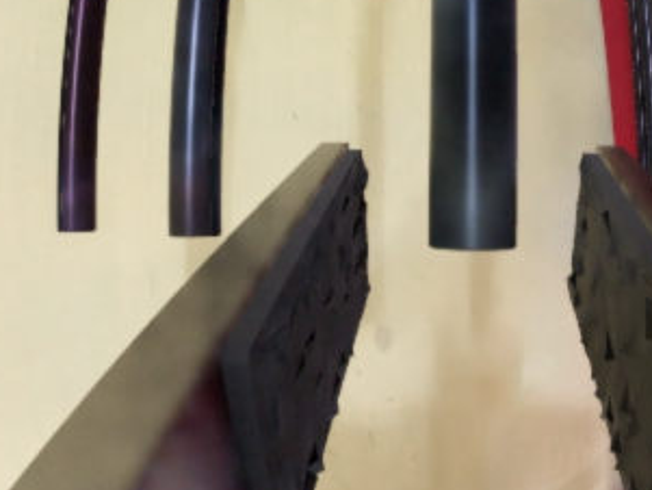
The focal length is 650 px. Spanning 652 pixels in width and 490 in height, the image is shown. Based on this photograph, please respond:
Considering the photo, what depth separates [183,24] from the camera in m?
0.12

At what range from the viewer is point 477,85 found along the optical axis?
0.242ft

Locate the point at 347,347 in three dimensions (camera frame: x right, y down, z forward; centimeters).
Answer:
(0.2, 1.2, 7.7)

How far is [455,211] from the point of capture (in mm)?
75

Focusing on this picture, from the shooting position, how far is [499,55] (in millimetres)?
74

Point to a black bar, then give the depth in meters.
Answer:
(475,213), 0.075 meters

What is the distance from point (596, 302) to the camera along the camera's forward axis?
7.0cm

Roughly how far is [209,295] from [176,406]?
14 mm

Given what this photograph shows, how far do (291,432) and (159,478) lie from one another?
0.02 m

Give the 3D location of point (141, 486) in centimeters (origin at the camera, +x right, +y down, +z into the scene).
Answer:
(-1.0, 1.2, 3.2)

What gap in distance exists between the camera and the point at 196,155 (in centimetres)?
12.2

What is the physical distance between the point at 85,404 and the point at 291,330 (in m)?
0.02

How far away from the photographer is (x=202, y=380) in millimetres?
40

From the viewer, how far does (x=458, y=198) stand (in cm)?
7.5
